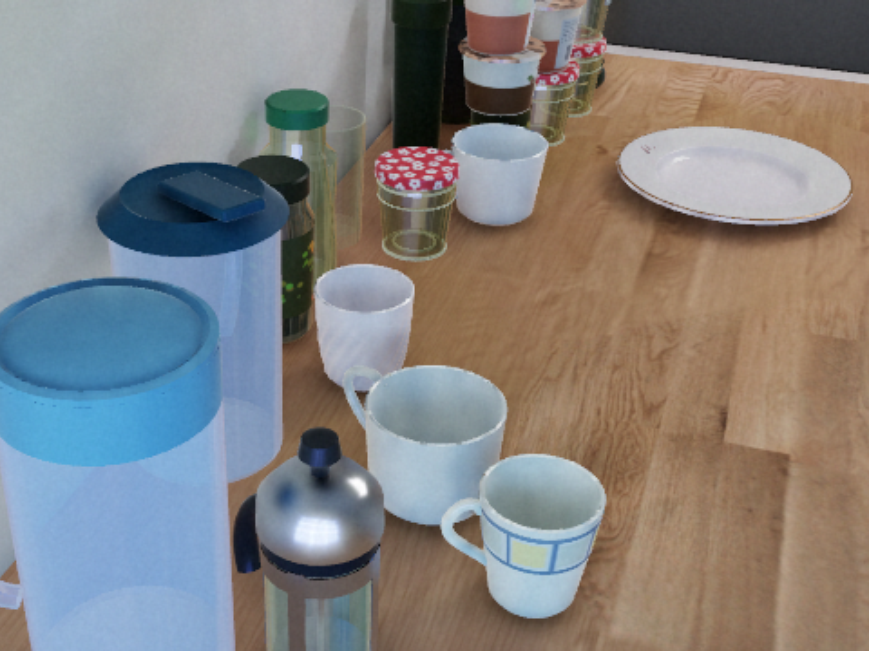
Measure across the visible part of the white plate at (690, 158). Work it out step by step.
True size ≈ 24.6 cm
Opposite edges: (617, 160), (852, 190)
Size in the image = sqrt((852 - 617)^2 + (190 - 160)^2) = 237 px
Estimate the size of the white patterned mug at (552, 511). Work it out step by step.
True size ≈ 9.7 cm
Opposite edges: (487, 580), (590, 472)
Size in the image = sqrt((590 - 487)^2 + (580 - 472)^2) = 149 px
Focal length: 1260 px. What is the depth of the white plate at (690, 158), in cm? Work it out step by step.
Distance = focal length * true size / size in the image = 1260 * 24.6 / 237 = 130.8 cm
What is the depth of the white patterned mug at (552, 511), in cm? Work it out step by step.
Distance = focal length * true size / size in the image = 1260 * 9.7 / 149 = 82.0 cm
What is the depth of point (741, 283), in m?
1.196
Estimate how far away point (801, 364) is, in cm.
107.4
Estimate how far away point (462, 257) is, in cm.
123.5
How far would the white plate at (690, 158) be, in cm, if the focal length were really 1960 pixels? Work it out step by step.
Distance = focal length * true size / size in the image = 1960 * 24.6 / 237 = 203.4 cm
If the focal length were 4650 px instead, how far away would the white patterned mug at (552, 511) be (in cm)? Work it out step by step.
Distance = focal length * true size / size in the image = 4650 * 9.7 / 149 = 302.7 cm
